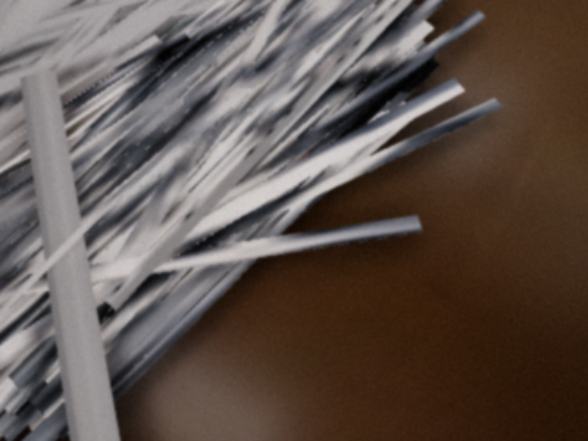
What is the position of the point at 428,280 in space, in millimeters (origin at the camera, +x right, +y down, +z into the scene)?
(38, 17, 125)

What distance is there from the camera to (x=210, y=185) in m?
0.12

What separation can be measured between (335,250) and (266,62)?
0.06 metres

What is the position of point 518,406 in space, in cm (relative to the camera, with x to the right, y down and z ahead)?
(5.8, 4.8, 11.6)

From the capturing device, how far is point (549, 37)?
15.4 centimetres

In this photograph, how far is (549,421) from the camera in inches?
4.51

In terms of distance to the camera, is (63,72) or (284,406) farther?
(63,72)

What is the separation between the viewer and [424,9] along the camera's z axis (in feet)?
0.48

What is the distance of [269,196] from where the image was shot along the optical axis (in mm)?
119

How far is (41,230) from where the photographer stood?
0.11 m

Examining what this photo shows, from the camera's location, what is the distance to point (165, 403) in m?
0.11

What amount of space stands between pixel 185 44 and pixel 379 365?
115mm

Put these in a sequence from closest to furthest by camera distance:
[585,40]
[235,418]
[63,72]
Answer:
1. [235,418]
2. [63,72]
3. [585,40]

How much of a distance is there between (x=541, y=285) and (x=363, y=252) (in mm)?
51

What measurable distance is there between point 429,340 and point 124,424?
8.4cm

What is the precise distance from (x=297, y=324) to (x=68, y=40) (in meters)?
0.12

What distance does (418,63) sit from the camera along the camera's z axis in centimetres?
13.8

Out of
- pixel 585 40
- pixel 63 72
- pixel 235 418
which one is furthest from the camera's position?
pixel 585 40

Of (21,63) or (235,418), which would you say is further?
(21,63)

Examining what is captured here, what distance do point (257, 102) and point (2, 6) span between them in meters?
0.10

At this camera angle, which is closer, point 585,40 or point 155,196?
point 155,196

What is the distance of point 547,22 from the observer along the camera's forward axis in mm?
157

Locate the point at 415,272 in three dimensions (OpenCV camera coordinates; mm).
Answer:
(35, 15, 126)
